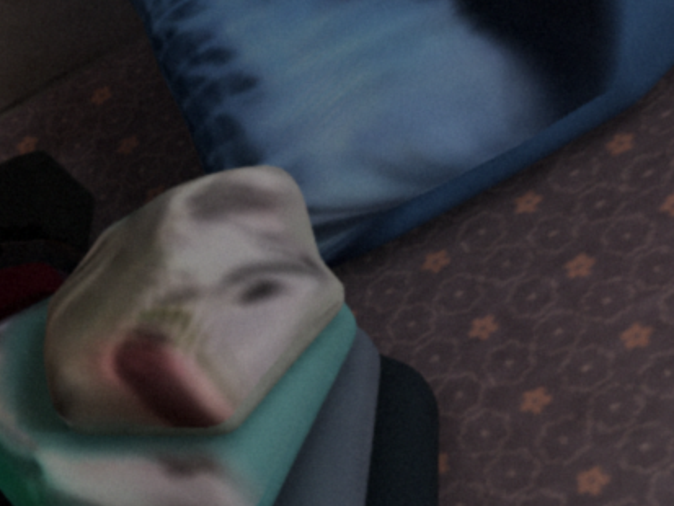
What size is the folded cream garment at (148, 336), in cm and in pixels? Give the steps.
Actual size ≈ 22.8 cm
Edges: (47, 387), (318, 251)
Size in pixels = √((318 - 47)² + (387 - 251)²) = 303 px
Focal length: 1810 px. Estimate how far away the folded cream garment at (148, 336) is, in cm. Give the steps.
Depth = focal length · actual size / size in pixels = 1810 · 22.8 / 303 = 136.2 cm
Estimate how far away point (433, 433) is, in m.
1.46
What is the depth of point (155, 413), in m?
1.30
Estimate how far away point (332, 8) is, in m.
1.63
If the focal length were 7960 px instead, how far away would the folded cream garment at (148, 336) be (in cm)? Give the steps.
Depth = focal length · actual size / size in pixels = 7960 · 22.8 / 303 = 599.0 cm
